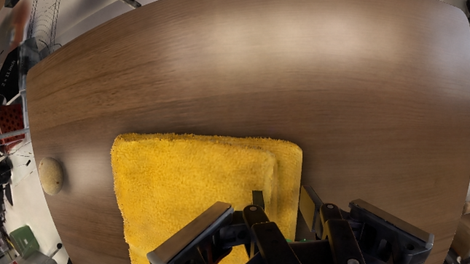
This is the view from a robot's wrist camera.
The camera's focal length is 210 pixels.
> How far from the camera would you say the potato toy seen at (52, 187) is?
7.8 inches.
> What is the lateral distance, with direction, from the gripper tips to the potato toy seen at (52, 187)?
Left by 11.1 inches.
> Compute the up-down displacement of the potato toy seen at (52, 187) from the gripper's pointing axis in the tool frame.
Down by 0.6 inches.
